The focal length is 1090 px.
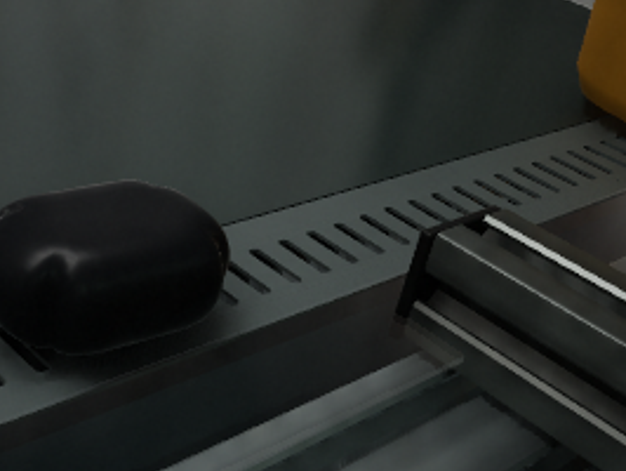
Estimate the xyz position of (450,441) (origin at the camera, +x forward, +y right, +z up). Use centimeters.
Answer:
(24.3, 3.0, -4.5)

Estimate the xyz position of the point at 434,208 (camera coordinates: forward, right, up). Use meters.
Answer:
(0.328, 0.035, 0.008)

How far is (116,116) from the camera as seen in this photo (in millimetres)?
336

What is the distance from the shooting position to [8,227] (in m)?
0.218

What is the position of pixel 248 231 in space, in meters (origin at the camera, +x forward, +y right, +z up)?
(0.291, -0.017, 0.001)

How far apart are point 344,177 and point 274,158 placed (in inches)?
0.86

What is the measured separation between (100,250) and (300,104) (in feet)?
0.561

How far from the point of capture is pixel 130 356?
0.756ft

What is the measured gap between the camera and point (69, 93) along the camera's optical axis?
344 mm

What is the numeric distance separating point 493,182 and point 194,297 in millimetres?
153

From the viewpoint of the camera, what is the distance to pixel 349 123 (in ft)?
1.216

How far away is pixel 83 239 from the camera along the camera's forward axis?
0.715 ft

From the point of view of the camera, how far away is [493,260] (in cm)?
25.3

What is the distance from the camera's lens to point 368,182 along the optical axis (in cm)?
33.3

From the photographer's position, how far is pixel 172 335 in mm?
241
